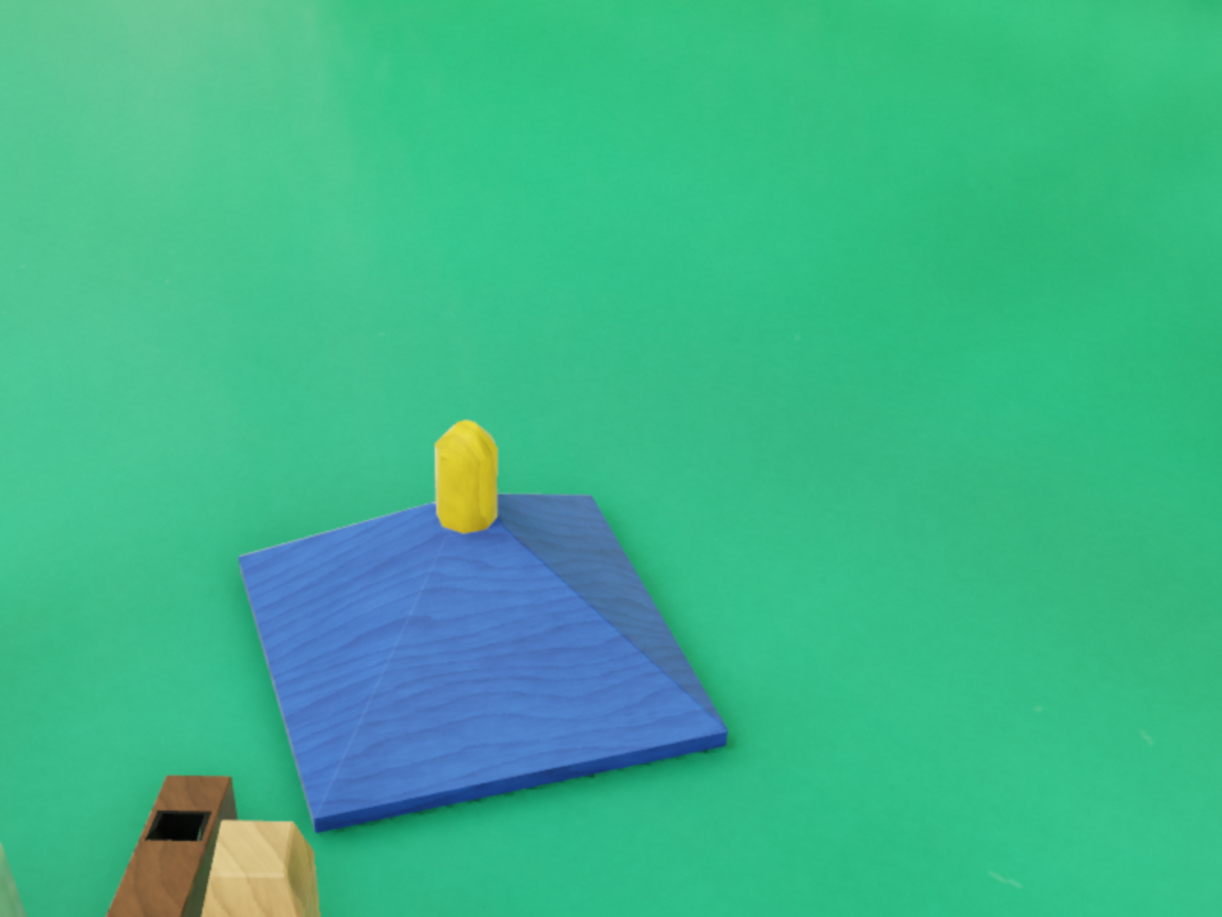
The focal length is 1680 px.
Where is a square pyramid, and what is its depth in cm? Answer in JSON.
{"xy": [383, 654], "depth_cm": 37.1}
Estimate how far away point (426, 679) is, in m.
0.370
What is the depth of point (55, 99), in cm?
67.5
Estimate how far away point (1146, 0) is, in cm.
75.7
